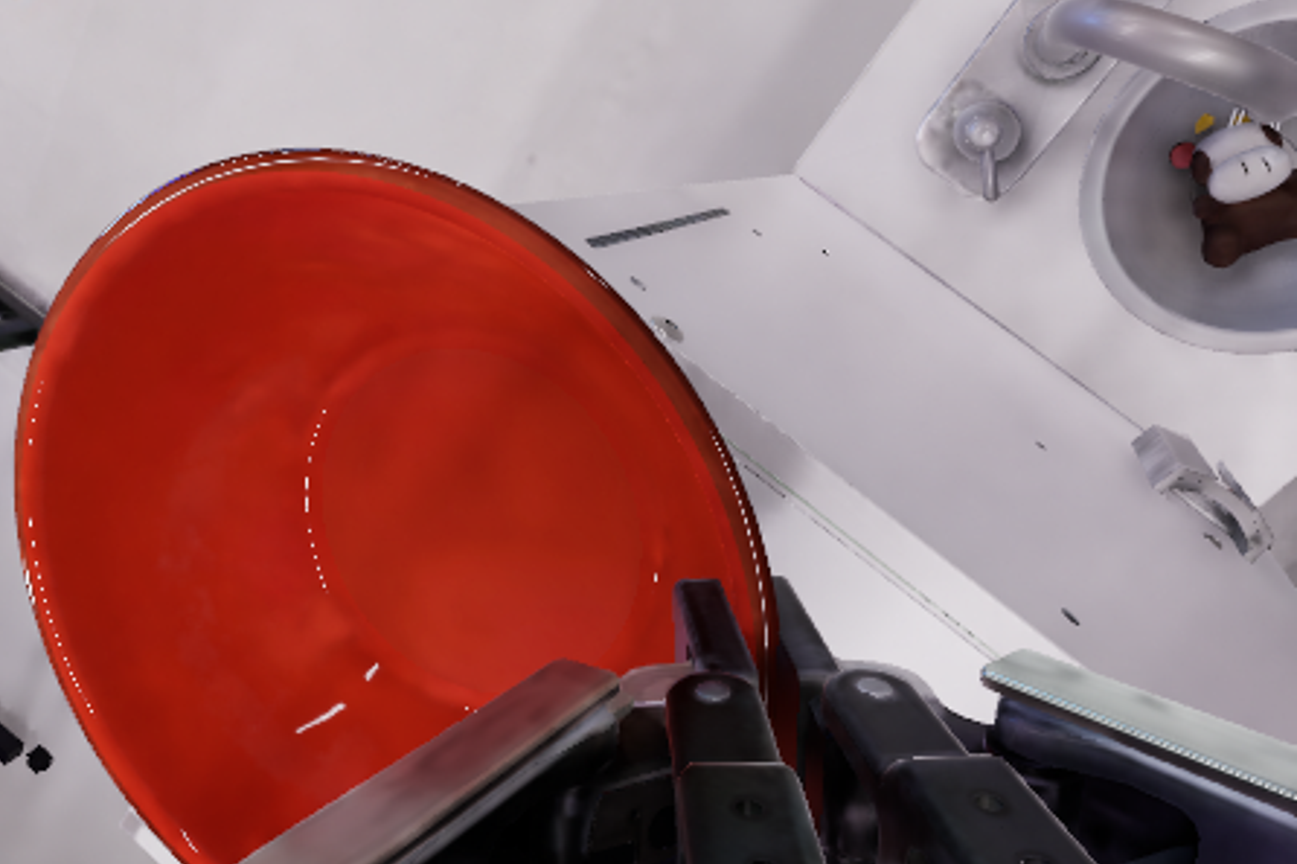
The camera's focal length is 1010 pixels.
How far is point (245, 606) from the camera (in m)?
0.239
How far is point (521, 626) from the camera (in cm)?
22.6
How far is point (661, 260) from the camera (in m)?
0.275
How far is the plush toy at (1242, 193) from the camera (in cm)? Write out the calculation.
True span ≈ 6.5 cm
Opposite edges: (1221, 129), (1261, 249)
Apparent span = √((1261 - 1221)² + (249 - 129)²) = 126 px
Depth = focal length × true span / apparent span = 1010 × 6.5 / 126 = 52.1 cm
